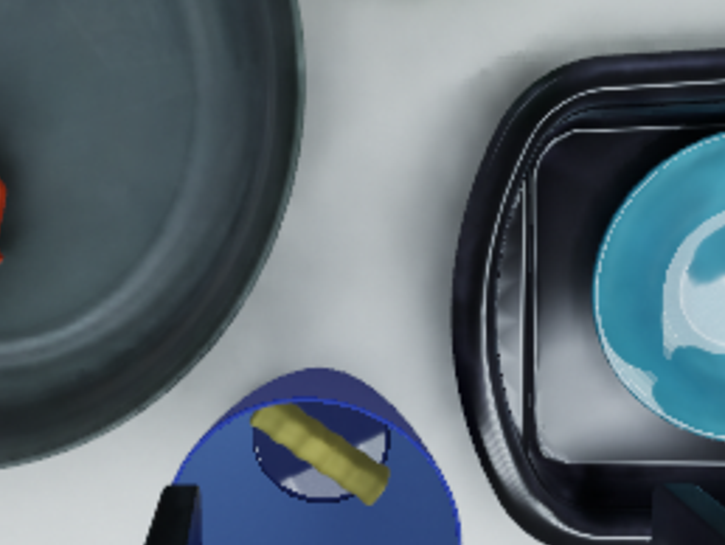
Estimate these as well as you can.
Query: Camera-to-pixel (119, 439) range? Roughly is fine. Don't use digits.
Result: eleven inches
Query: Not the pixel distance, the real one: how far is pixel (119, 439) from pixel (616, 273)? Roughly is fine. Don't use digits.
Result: seven inches
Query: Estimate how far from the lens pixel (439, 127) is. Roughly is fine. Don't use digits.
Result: eleven inches
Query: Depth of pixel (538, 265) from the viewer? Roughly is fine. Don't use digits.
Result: eleven inches
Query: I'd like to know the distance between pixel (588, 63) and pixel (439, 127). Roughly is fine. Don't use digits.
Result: two inches
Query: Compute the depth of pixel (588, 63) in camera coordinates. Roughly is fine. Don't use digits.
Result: nine inches
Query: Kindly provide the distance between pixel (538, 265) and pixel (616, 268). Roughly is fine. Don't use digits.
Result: one inch
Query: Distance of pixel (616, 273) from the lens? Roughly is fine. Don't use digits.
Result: ten inches
